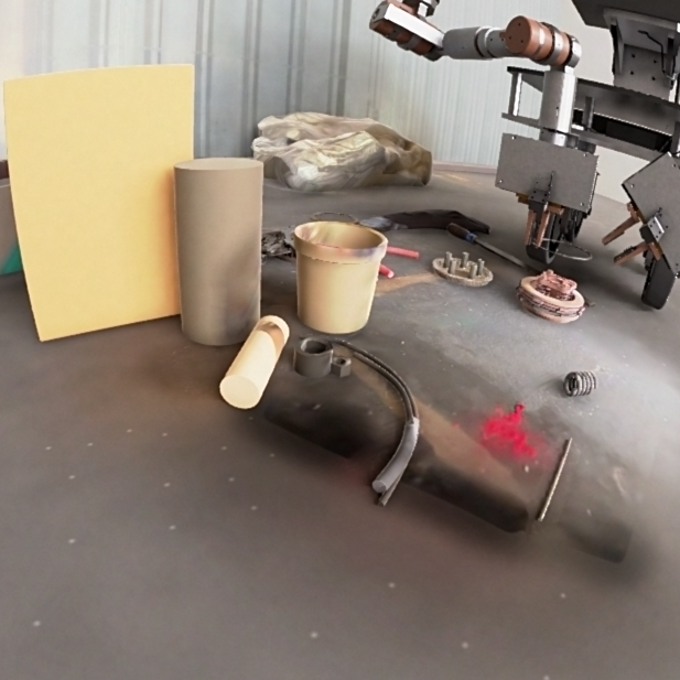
Input: What's the grey-brown cylinder @ (x=222, y=207)'s width (cm)? Round it. Tell me briefly.
Output: That'd be about 9cm.
Input: Does a 6cm opening suffice to grasp the tan pot across its width? (yes/no)
Output: no
Input: Would you say the crumpled sack or the curved cable is farther from the camera? Tell me briefly.
Output: That would be the crumpled sack.
